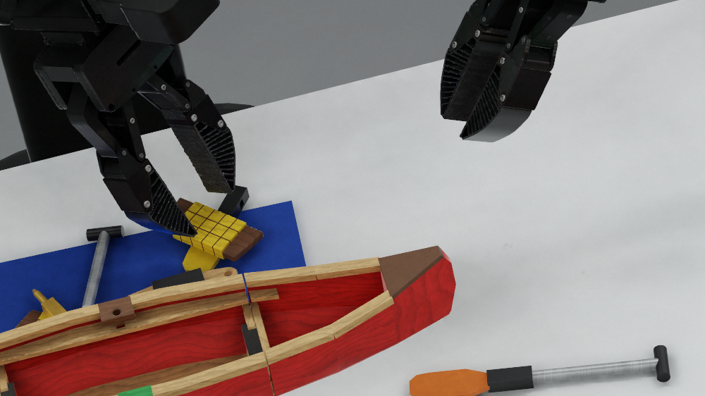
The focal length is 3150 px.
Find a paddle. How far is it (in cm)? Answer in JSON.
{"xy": [495, 379], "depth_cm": 208.4}
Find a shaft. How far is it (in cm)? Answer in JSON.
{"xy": [109, 233], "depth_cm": 224.9}
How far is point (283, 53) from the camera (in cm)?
354.4
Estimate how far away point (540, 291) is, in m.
2.152
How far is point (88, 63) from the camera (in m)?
2.111
